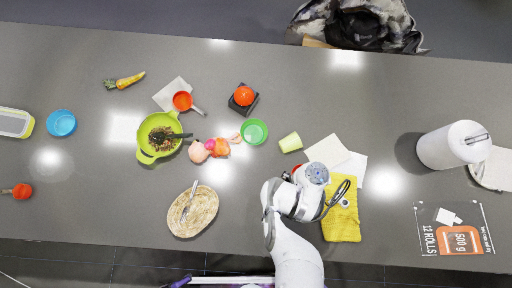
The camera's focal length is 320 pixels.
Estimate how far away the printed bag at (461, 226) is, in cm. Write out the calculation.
Physical size ~ 30.4 cm
Edge pixels: (417, 228), (487, 226)
Size in pixels = sqrt((487 - 417)**2 + (228 - 226)**2) = 70 px
Depth = focal length * physical size / size in pixels = 320 * 30.4 / 70 = 139.0 cm
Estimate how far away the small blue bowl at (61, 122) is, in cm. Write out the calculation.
Physical size ~ 12.4 cm
Edge pixels: (46, 122), (76, 122)
Size in pixels = 76 - 46 = 30 px
Depth = focal length * physical size / size in pixels = 320 * 12.4 / 30 = 132.3 cm
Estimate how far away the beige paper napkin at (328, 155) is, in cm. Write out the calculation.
Physical size ~ 12.3 cm
Edge pixels: (320, 140), (334, 165)
Size in pixels = sqrt((334 - 320)**2 + (165 - 140)**2) = 29 px
Depth = focal length * physical size / size in pixels = 320 * 12.3 / 29 = 135.7 cm
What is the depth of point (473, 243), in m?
1.314
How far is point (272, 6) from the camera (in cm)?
262.5
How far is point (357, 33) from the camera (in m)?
1.519
